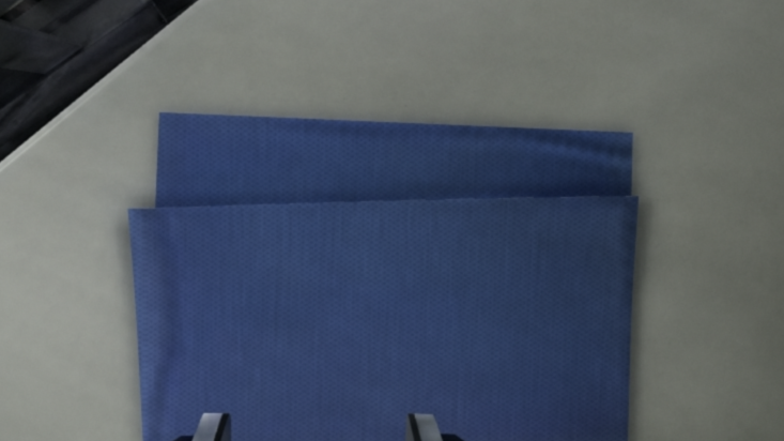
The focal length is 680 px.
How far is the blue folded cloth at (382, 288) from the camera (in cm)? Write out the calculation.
Real size ≈ 20.0 cm
Edges: (133, 283), (632, 295)
Apparent size = √((632 - 133)² + (295 - 283)²) = 499 px
Distance = focal length · real size / apparent size = 680 · 20.0 / 499 = 27.3 cm
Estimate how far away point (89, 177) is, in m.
0.273
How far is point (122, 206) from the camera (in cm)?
27.4
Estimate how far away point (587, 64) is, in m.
0.274
